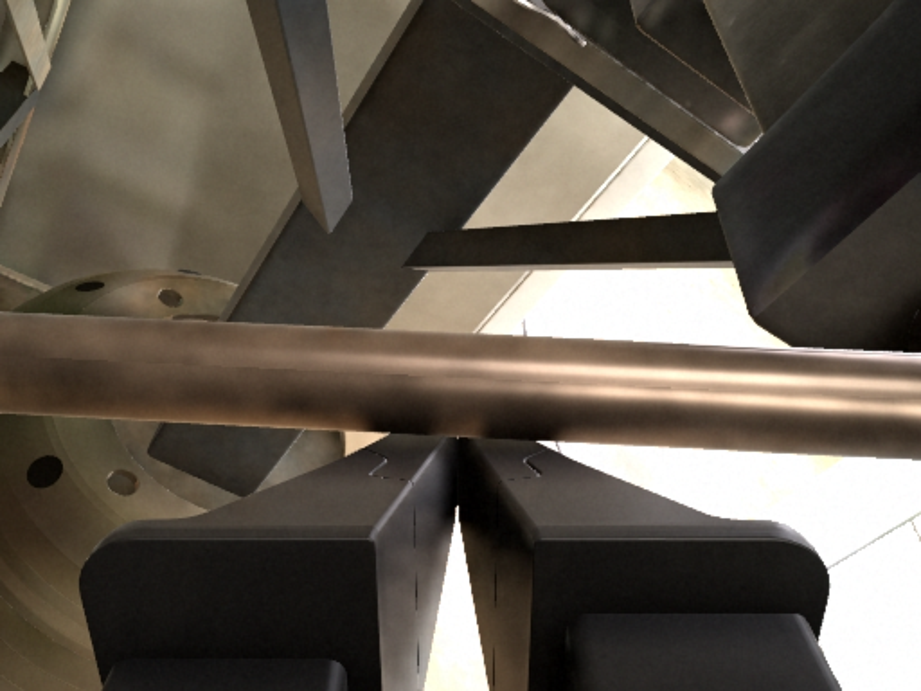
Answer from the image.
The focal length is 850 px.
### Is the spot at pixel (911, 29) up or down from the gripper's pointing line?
The gripper should go up.

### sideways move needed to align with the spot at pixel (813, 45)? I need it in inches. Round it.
About 3 in to the right.

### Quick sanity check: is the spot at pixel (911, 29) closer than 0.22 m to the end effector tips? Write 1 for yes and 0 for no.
1

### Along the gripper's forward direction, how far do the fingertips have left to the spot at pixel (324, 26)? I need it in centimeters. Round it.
Estimated 34 cm.

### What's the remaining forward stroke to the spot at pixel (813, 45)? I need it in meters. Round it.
0.04 m or so.

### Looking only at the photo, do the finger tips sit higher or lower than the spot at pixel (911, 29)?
In the photo, the finger tips appear lower than the spot at pixel (911, 29).

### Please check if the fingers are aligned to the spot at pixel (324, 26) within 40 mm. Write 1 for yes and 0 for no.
0

